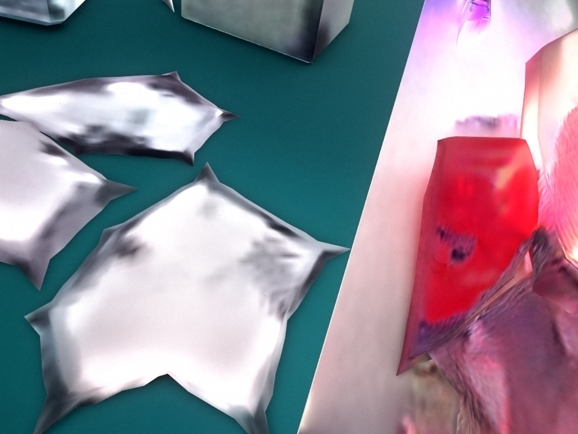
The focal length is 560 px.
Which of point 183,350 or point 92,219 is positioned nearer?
point 183,350

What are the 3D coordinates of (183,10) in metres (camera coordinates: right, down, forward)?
(-0.117, -0.229, 0.621)

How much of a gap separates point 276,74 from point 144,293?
0.998 ft

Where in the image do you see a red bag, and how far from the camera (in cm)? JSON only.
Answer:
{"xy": [460, 202], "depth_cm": 135.6}

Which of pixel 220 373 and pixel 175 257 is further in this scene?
pixel 175 257

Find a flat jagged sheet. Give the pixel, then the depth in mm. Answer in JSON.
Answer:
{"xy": [185, 280], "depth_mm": 365}

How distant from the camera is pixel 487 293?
1.283m

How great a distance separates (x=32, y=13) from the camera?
55.7cm

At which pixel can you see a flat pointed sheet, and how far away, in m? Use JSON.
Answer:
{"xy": [154, 113], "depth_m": 0.487}

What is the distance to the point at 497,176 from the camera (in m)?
1.445

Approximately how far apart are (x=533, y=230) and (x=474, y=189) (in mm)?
179

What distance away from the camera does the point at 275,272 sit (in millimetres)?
381

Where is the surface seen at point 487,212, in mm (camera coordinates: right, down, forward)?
(484, -12, 1360)

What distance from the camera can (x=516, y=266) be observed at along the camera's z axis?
1.361m

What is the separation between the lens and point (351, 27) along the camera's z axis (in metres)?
0.673

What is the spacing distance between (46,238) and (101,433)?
0.466 feet

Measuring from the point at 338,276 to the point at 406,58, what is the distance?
1.127 feet

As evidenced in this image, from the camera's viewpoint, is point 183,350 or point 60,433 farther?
point 183,350

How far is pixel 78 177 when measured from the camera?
41.9 cm

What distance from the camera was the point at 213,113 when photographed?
1.645 ft
